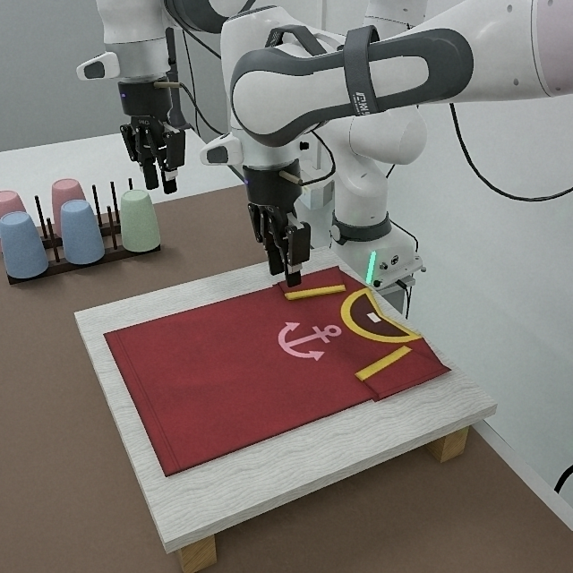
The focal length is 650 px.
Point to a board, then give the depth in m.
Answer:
[286, 468], 0.754 m

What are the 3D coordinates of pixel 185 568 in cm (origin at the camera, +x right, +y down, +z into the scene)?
(-11.7, 32.6, 74.7)

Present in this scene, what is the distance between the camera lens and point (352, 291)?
1044 mm

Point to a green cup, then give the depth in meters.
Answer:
(142, 237), 1.295 meters

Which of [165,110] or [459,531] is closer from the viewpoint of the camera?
[459,531]

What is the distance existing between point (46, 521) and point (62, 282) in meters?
0.554

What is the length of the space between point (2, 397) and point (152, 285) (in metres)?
0.356

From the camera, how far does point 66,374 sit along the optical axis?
1042mm

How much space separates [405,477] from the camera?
0.875 metres

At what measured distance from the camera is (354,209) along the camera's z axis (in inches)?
52.11

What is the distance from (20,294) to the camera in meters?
1.227

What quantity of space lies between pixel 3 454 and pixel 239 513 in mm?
399

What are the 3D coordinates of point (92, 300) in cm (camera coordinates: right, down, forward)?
(-36.3, 2.6, 121.1)

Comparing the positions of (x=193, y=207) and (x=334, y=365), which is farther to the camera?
(x=193, y=207)

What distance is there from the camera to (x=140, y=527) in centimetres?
81.0

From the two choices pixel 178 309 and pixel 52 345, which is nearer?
pixel 178 309

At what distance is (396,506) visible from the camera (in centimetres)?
83.7

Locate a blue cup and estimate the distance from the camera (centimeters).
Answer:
[81, 236], 124.1 centimeters

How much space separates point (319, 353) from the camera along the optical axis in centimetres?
91.7

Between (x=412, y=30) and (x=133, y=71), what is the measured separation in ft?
1.544

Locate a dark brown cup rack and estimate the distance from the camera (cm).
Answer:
(63,266), 127.8 cm
